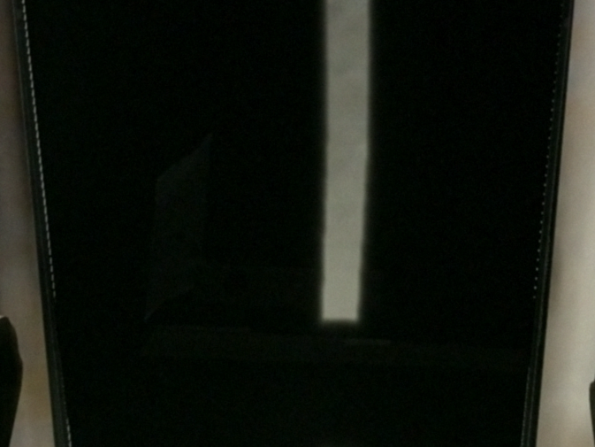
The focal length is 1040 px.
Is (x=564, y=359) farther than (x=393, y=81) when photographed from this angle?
Yes

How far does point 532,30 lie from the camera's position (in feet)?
0.424

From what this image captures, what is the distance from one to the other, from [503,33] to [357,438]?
6.5 centimetres

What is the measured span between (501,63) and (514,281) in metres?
0.031

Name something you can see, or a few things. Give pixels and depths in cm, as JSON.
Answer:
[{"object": "dark flat slab", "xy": [388, 212], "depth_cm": 14.1}]

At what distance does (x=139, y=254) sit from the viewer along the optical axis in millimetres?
147

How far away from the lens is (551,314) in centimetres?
16.8

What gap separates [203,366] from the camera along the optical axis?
0.154 metres

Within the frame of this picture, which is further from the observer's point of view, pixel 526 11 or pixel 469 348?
pixel 469 348

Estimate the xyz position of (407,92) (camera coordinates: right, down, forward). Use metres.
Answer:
(0.014, -0.017, 0.134)

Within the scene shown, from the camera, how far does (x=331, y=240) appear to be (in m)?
0.143

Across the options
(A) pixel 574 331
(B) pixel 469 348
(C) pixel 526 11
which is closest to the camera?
(C) pixel 526 11

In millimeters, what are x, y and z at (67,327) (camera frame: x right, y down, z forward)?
(-34, 15, 153)

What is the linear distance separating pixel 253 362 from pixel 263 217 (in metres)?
0.023

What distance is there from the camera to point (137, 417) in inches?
6.24

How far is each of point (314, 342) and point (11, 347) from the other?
0.140 ft

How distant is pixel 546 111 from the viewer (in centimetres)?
13.3

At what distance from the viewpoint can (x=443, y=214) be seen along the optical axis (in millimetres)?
140
